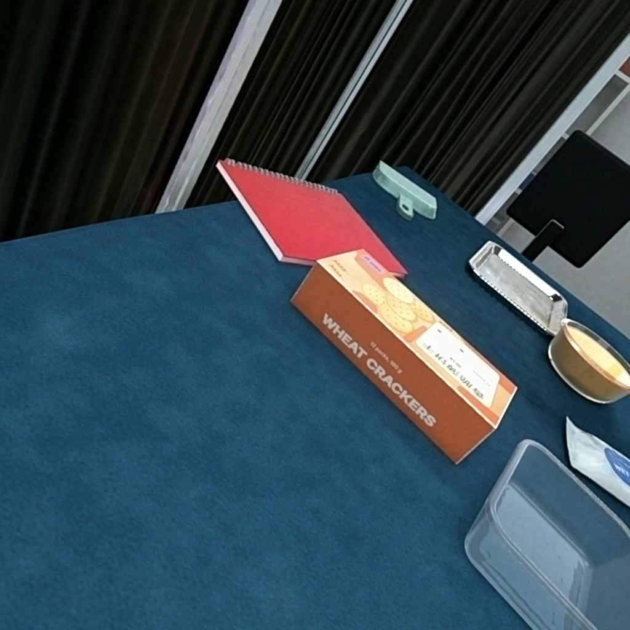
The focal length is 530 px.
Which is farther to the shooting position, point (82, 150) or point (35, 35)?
point (82, 150)

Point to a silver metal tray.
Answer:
(544,307)

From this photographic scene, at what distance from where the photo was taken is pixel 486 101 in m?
1.174

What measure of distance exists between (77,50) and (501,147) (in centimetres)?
106.2

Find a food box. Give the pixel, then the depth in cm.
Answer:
(414, 362), 42.9 cm

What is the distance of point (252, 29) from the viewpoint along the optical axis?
1.982 ft

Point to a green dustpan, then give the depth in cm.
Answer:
[397,187], 93.2 cm

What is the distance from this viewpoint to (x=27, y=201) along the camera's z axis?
0.508 m

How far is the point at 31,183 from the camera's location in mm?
495

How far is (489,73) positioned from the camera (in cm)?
113.2

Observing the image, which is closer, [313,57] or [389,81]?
[313,57]

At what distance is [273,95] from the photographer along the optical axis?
2.589 feet

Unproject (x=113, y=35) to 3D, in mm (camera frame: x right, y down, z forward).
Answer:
(-175, -242, 458)

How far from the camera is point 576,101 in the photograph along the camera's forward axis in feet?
3.995

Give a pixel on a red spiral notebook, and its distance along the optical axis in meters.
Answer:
(293, 213), 0.608 meters

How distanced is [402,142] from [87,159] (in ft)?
2.671

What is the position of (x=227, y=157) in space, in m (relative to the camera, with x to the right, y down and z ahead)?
(-0.132, -0.240, 0.802)

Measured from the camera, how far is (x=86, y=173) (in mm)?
552

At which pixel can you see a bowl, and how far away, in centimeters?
[584, 368], 67.3 centimeters

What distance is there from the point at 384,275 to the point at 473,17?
2.641 feet

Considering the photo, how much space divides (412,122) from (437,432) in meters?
0.907

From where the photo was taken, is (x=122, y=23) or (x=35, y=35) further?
(x=122, y=23)
